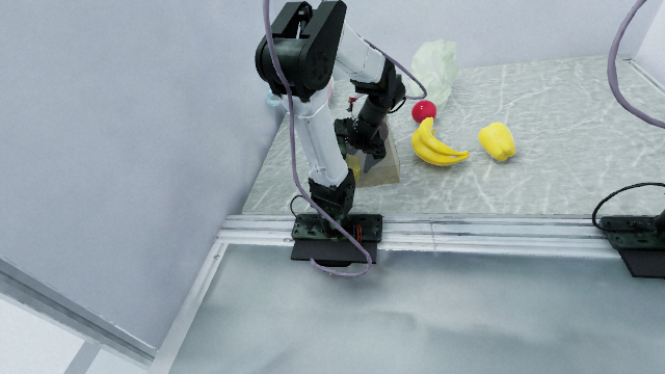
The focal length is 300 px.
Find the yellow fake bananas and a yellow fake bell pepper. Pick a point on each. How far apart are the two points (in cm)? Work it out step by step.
Yellow fake bananas: at (428, 150), depth ≈ 75.9 cm
Yellow fake bell pepper: at (499, 150), depth ≈ 72.7 cm
Difference across the image ≈ 15.8 cm
Depth difference = 75.9 − 72.7 = 3.2 cm
Total distance = √(difference across the image² + depth difference²) = √(15.8² + 3.2²) = 16.1 cm
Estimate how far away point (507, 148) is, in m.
0.72
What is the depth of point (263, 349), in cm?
53.3
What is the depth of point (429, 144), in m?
0.75
